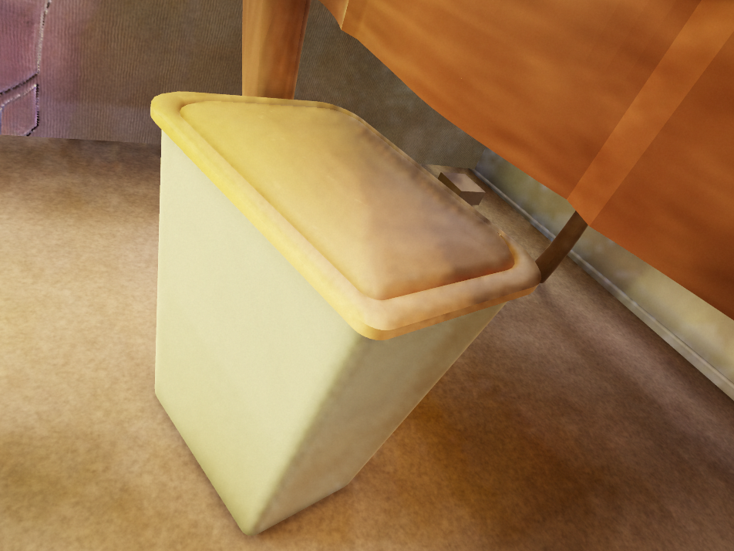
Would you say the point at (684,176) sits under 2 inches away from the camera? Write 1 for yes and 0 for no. 0
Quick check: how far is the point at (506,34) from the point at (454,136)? 29.5 inches
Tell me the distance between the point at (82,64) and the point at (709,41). 23.1 inches
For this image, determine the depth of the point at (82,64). 20.9 inches
